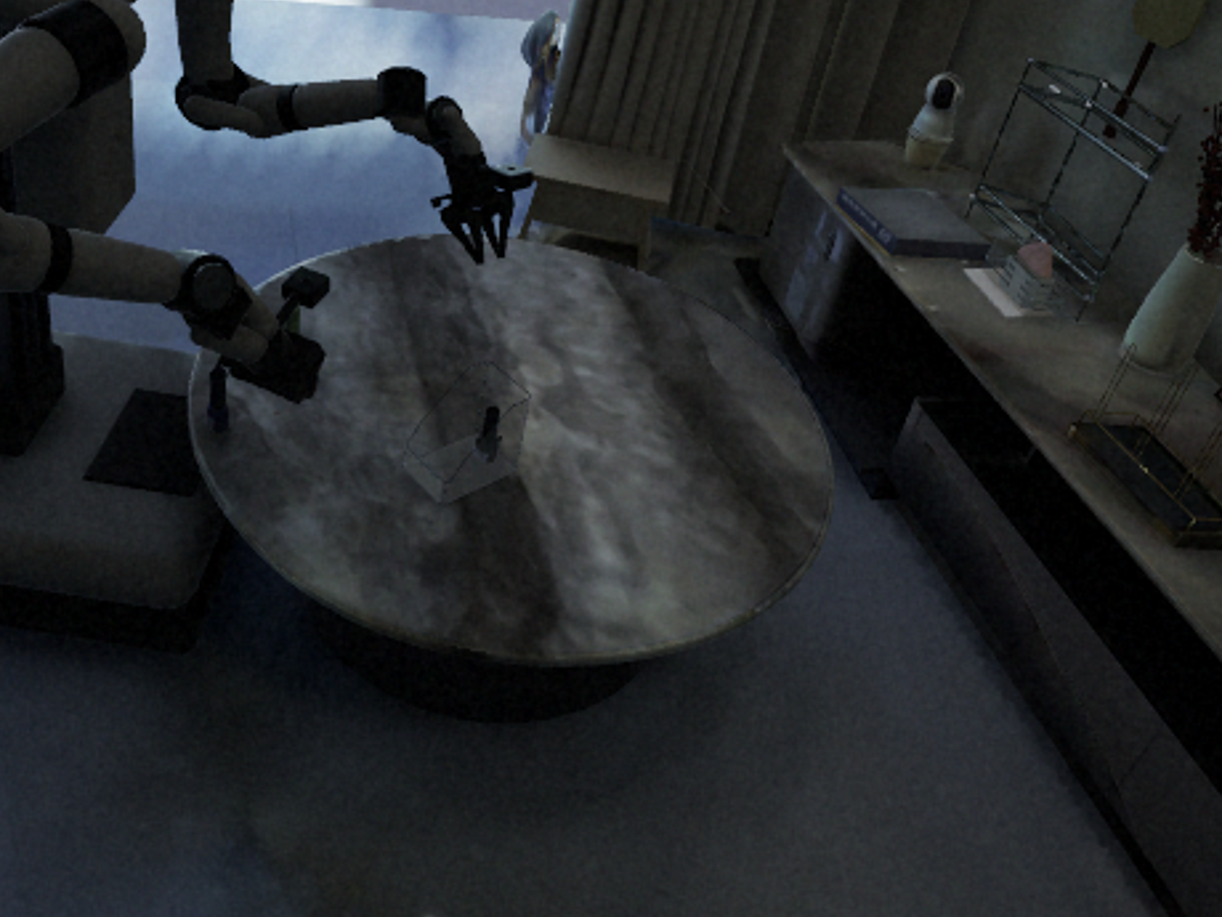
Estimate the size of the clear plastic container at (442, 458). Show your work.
Actual size: about 17.6 cm
Edge pixels: (427, 492), (520, 385)
Size in pixels = sqrt((520 - 427)^2 + (492 - 385)^2) = 142 px
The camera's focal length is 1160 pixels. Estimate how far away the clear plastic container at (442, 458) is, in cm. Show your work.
Distance = focal length * actual size / size in pixels = 1160 * 17.6 / 142 = 143.8 cm
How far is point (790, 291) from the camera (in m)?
2.376
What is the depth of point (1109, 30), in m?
2.176
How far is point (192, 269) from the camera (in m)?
1.122
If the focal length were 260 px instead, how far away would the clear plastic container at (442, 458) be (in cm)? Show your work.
Distance = focal length * actual size / size in pixels = 260 * 17.6 / 142 = 32.2 cm
